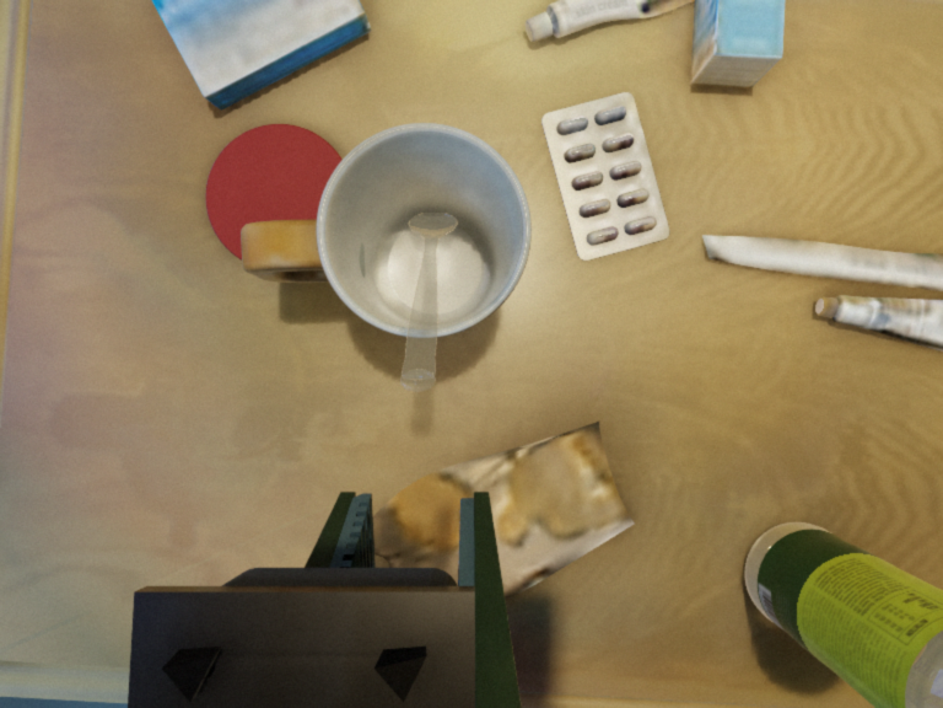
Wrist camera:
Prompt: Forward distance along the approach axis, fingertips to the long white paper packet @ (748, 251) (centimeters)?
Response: 26.3 cm

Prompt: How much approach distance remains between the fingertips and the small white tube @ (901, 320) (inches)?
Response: 9.7 in

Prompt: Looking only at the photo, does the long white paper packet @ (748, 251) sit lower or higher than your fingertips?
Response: higher

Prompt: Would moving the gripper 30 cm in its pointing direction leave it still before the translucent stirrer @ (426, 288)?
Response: no

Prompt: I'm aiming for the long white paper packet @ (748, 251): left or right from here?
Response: right

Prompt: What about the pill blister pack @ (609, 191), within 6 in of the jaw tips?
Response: no

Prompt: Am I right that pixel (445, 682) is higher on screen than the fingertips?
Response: no

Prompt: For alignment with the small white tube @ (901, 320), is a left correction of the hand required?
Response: no

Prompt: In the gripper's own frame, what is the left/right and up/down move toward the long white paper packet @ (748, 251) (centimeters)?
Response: right 18.0 cm / up 2.8 cm

